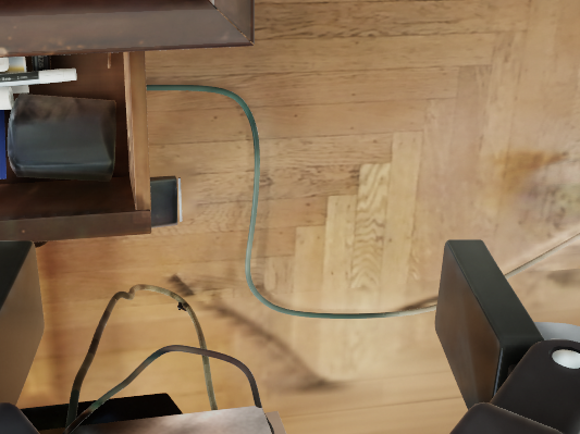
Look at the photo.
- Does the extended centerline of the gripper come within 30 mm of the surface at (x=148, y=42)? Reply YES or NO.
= NO
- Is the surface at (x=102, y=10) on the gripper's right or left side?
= left
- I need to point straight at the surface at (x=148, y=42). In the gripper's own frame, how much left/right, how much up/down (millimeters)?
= 54 left, 41 down
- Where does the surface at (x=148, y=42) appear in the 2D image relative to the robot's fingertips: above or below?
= above
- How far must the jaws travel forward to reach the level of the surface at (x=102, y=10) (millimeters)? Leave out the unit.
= 368
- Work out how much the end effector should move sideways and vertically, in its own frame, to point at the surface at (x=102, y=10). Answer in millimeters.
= 83 left, 21 down
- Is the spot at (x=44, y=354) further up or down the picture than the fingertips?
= down
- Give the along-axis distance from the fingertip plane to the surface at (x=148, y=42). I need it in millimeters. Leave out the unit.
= 362
